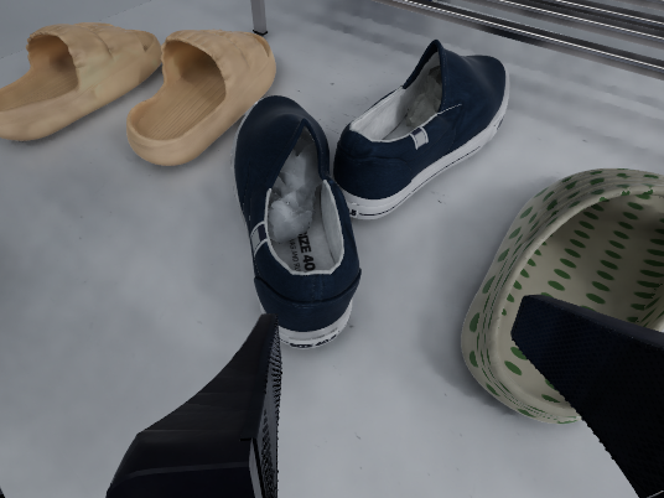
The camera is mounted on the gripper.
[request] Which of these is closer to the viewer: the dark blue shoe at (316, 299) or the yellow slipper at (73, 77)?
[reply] dark blue shoe
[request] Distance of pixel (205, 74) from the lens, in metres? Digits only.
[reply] 0.397
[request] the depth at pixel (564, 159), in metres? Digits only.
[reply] 0.358
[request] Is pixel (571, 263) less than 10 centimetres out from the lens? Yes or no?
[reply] No
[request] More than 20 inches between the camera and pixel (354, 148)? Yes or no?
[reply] No
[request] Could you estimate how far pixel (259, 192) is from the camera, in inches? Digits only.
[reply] 8.8
